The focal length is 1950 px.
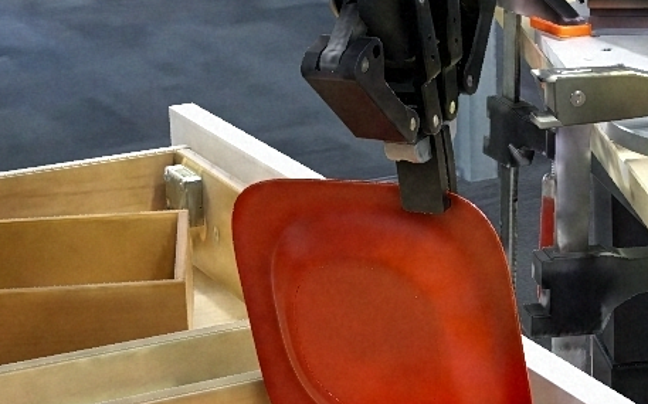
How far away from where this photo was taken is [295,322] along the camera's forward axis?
0.914m

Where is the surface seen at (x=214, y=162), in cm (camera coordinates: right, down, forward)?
(-7.7, -2.8, 137.4)

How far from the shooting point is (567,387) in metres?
0.891

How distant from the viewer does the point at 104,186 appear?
139.4 centimetres

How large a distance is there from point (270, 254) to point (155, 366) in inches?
5.59

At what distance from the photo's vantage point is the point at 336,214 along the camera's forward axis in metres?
0.889

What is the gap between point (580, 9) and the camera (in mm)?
1314

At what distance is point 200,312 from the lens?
1.310 metres

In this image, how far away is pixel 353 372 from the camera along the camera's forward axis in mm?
907

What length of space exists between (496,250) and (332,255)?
8.0cm

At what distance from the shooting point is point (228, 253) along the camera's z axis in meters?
1.336

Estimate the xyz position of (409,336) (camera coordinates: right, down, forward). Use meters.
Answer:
(0.038, 0.061, 0.879)
